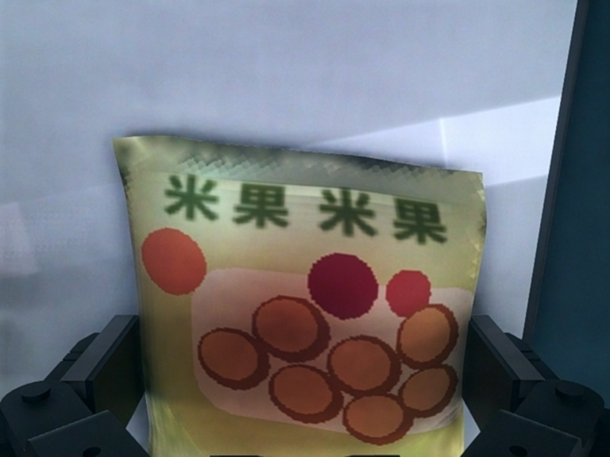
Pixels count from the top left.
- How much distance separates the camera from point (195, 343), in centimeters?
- About 12.5 cm.
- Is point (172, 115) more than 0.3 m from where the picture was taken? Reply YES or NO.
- NO
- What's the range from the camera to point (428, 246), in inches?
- Depth: 4.9 in.
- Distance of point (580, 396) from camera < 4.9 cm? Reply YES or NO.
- NO
